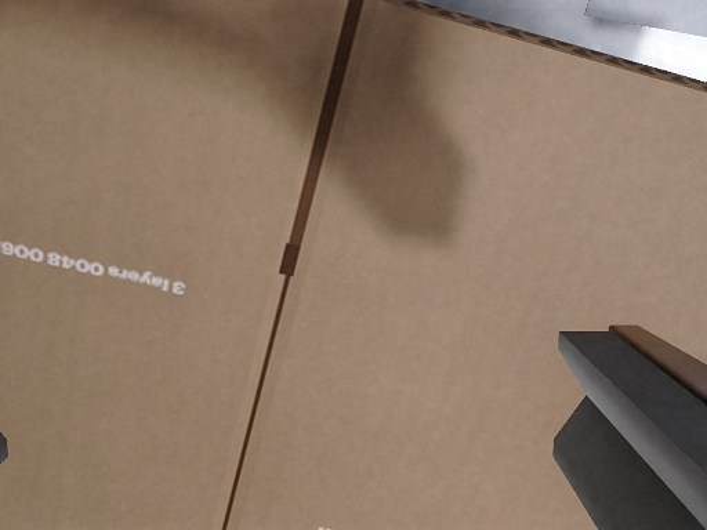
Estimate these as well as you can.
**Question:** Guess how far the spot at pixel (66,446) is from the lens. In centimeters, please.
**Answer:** roughly 17.7 cm

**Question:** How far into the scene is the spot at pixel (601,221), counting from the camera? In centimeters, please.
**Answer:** roughly 14.9 cm

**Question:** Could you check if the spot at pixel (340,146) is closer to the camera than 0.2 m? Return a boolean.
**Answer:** true

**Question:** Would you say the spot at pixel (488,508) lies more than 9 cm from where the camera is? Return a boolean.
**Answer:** true

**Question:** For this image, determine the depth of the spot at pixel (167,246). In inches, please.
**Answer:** roughly 6.0 in

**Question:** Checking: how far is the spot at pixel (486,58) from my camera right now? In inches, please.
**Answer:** roughly 5.3 in

